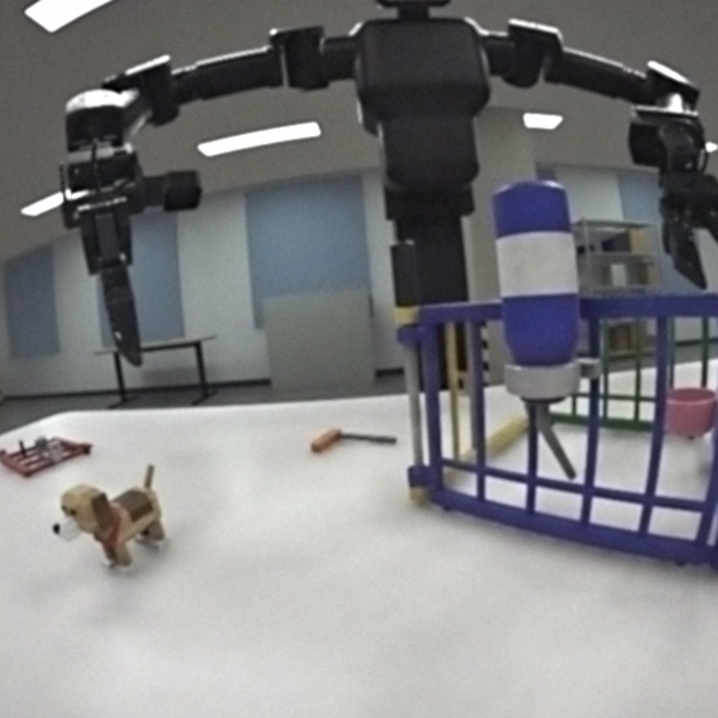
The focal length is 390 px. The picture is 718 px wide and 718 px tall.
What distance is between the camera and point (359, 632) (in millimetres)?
121

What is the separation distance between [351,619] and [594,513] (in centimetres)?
13.5

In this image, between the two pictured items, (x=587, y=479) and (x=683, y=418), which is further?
(x=683, y=418)

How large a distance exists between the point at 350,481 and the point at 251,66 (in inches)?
29.15

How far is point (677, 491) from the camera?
0.544ft

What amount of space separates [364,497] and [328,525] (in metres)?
0.037

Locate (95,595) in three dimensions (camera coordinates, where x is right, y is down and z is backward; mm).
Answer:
(-124, 110, -133)

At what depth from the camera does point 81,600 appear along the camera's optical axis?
0.127 m

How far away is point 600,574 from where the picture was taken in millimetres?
125

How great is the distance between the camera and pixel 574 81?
1.903ft

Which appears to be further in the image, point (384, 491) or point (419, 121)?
point (419, 121)

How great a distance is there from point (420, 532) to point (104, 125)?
0.544 metres

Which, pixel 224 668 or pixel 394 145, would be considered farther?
pixel 394 145

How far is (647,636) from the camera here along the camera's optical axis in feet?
0.278

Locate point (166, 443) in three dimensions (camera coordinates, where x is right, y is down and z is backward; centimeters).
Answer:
(-20.0, 8.8, -37.0)

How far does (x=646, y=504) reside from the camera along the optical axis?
0.121 meters

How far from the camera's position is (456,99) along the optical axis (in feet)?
1.924
